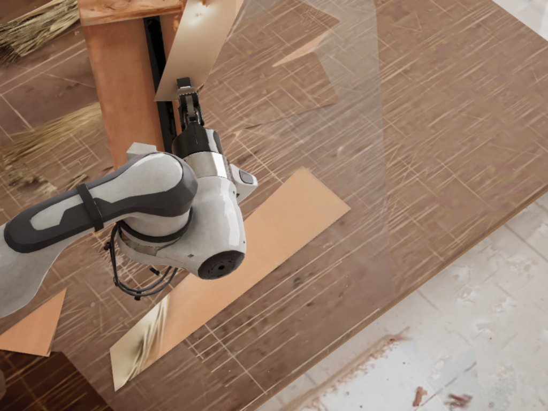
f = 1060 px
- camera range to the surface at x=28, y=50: 8.5 feet.
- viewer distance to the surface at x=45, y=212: 4.4 feet.
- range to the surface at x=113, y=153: 7.0 feet.
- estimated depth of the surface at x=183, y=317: 7.1 feet.
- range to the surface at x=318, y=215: 7.6 feet.
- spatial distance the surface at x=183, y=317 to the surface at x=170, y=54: 2.2 feet.
